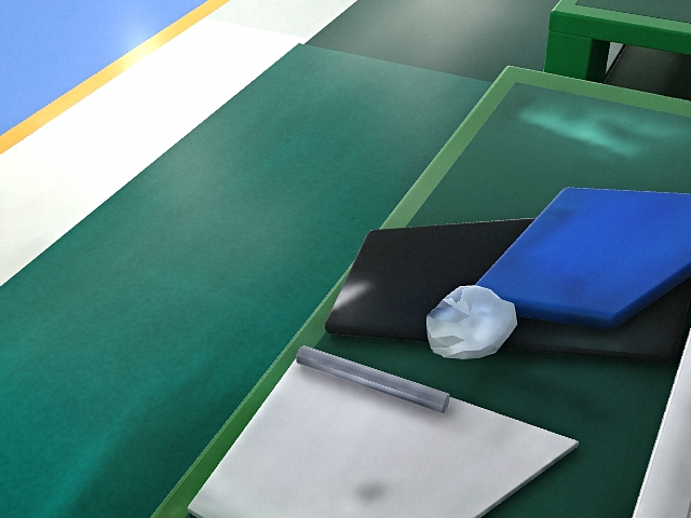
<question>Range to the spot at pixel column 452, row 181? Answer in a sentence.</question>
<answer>From the lens, the spot at pixel column 452, row 181 is about 56.2cm away.</answer>
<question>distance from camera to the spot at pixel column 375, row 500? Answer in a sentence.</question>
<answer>The spot at pixel column 375, row 500 lies at roughly 37.0cm from the camera.</answer>
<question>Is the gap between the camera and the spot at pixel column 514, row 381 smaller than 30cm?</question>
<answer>No.</answer>
